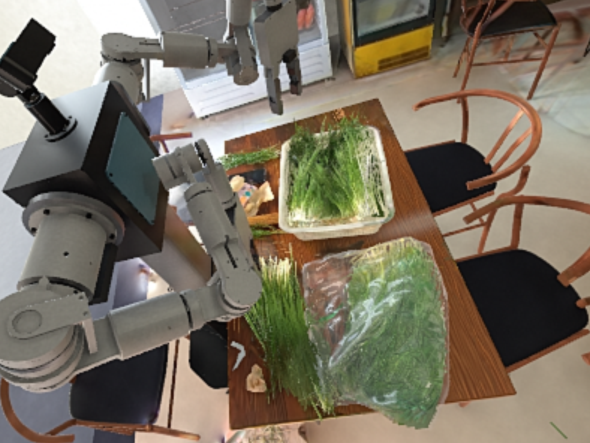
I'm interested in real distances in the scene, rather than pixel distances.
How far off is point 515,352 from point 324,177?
835 millimetres

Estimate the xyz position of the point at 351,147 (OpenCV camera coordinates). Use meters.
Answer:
(0.184, -0.249, 1.208)

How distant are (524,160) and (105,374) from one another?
1.800 metres

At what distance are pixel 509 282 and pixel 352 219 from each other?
0.644 metres

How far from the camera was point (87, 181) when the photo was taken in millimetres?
594

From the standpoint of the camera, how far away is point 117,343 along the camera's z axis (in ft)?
1.886

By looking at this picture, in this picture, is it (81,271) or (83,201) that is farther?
(83,201)

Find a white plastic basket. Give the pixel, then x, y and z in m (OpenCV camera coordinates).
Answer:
[390,211], at (0.275, -0.027, 1.050)

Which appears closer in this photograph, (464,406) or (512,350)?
(512,350)

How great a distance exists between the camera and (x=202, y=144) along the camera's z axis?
763mm

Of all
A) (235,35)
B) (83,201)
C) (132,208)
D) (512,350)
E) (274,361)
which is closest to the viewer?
(83,201)

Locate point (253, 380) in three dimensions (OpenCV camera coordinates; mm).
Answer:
(-116, 440, 918)

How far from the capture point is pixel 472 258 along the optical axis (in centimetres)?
137.7

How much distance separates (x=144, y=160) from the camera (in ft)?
2.640

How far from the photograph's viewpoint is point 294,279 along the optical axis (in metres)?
1.044

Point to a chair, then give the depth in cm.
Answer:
[518,283], 127.3 cm

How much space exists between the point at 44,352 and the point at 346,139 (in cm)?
107.4

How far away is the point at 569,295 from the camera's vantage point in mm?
1227

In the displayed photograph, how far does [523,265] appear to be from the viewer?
1311 mm

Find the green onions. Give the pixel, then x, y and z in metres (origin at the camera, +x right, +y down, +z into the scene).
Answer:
(316, 193), at (0.066, -0.090, 1.164)
